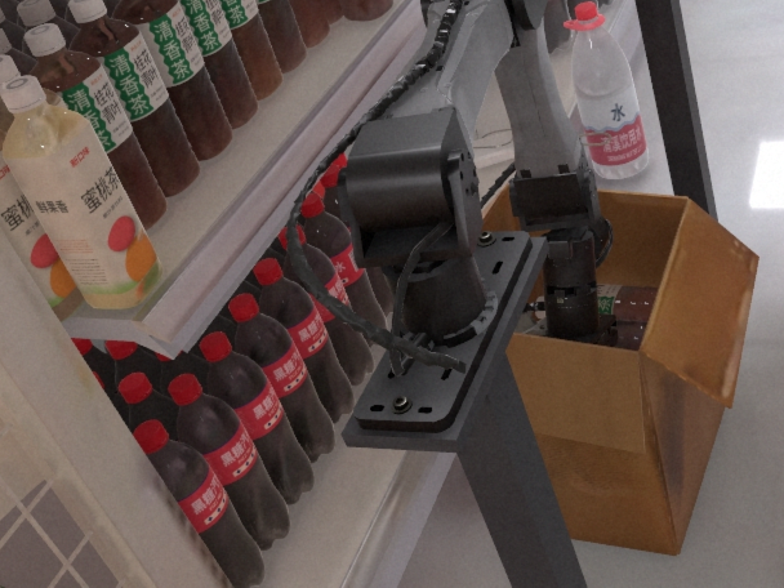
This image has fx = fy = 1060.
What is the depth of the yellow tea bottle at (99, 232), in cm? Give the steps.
Actual size ≈ 18.4 cm
Endpoints: (29, 109), (140, 304)
Apparent size = √((140 - 29)² + (304 - 109)²) = 224 px
Depth = focal length × actual size / apparent size = 1060 × 18.4 / 224 = 87.1 cm
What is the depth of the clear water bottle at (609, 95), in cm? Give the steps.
Actual size ≈ 9.8 cm
Endpoints: (577, 103), (635, 90)
Apparent size = √((635 - 577)² + (103 - 90)²) = 59 px
Depth = focal length × actual size / apparent size = 1060 × 9.8 / 59 = 176.1 cm
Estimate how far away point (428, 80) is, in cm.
76.3
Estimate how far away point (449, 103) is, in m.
0.731
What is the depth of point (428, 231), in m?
0.714
